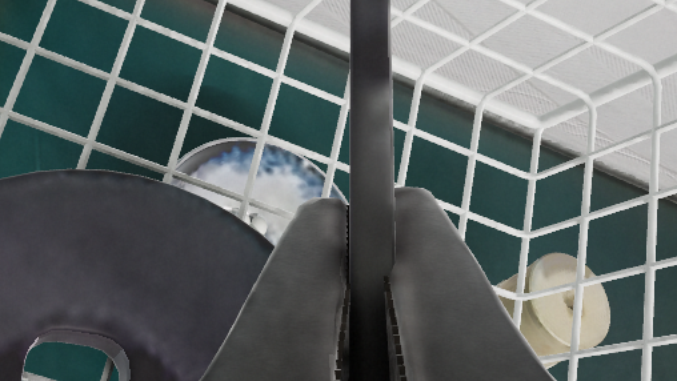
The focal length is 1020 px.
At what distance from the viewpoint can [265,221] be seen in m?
0.544

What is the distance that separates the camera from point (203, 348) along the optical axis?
0.522ft

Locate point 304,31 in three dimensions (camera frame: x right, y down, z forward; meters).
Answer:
(-0.007, -0.032, 0.205)

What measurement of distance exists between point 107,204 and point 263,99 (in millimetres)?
444

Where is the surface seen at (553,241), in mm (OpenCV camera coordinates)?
(139, 33, 658)

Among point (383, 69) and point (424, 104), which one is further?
point (424, 104)

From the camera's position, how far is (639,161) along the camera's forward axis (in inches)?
29.13

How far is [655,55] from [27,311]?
21.75 inches

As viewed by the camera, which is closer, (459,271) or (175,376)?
(459,271)

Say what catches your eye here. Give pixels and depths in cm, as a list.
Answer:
- white wire basket [533,120]: 21.9 cm

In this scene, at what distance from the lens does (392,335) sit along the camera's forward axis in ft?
0.223

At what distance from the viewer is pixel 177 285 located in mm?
162

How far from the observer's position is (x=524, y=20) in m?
0.626

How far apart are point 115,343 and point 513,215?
20.44 inches

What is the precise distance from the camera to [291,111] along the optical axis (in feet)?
1.996

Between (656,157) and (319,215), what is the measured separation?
0.110 metres

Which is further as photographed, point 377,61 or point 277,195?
point 277,195

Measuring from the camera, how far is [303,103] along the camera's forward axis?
2.017 feet
